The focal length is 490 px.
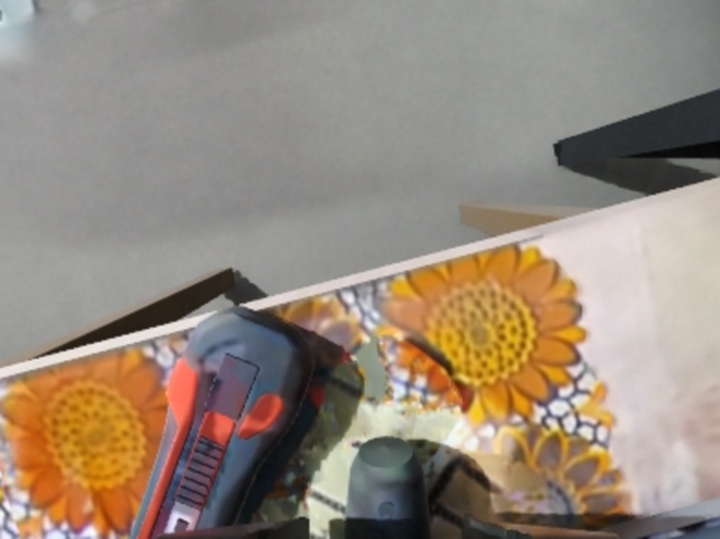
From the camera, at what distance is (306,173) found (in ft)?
3.517

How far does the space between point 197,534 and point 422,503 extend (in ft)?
0.257

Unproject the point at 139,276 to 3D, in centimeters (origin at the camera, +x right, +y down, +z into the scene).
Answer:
(-49.2, 0.8, 113.2)

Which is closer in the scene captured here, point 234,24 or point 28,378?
point 28,378

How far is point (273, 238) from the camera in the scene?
3.606 ft

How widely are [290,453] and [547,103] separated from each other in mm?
1025

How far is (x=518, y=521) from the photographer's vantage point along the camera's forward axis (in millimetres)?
197

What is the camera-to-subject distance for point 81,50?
1060 mm

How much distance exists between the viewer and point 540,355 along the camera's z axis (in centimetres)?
18.6

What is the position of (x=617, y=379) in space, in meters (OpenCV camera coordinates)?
(0.099, 0.041, 0.187)

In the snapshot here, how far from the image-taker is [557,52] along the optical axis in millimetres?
996

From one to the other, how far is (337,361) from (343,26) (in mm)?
1002

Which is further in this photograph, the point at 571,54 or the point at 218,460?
the point at 571,54

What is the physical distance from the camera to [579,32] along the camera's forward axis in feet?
3.235

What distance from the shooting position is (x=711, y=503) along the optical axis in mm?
188

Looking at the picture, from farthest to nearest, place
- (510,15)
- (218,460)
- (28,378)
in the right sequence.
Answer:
(510,15), (28,378), (218,460)

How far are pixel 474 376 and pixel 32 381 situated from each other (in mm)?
170

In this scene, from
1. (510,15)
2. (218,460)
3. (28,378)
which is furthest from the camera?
(510,15)

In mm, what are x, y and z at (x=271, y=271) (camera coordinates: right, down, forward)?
(-194, -3, 1111)

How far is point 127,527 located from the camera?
0.679 feet

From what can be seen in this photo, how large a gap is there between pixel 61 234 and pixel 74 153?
18.4 cm

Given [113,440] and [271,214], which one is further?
[271,214]

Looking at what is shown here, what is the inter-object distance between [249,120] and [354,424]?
98.1 cm
